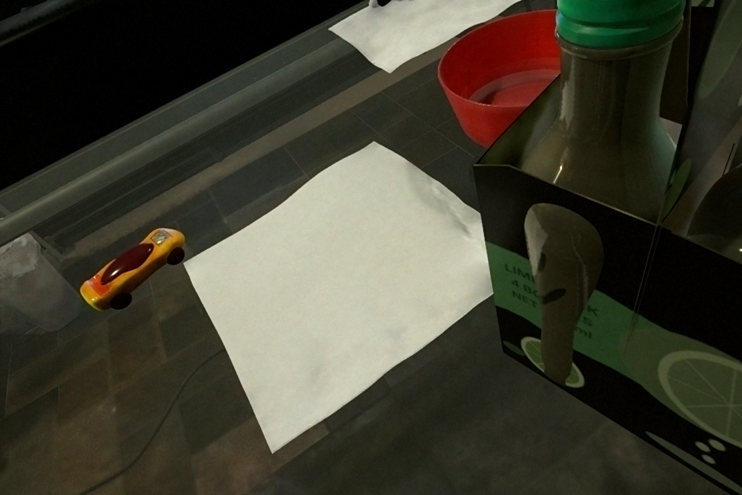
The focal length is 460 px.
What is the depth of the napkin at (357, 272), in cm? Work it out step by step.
Physical size ≈ 16.4 cm
Edges: (229, 357), (463, 202)
Size in pixels = sqrt((463 - 229)^2 + (357 - 202)^2) = 281 px
Depth = focal length * physical size / size in pixels = 460 * 16.4 / 281 = 26.8 cm
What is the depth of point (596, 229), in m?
0.123
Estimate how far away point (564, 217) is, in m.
0.127
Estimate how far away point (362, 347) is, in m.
0.231
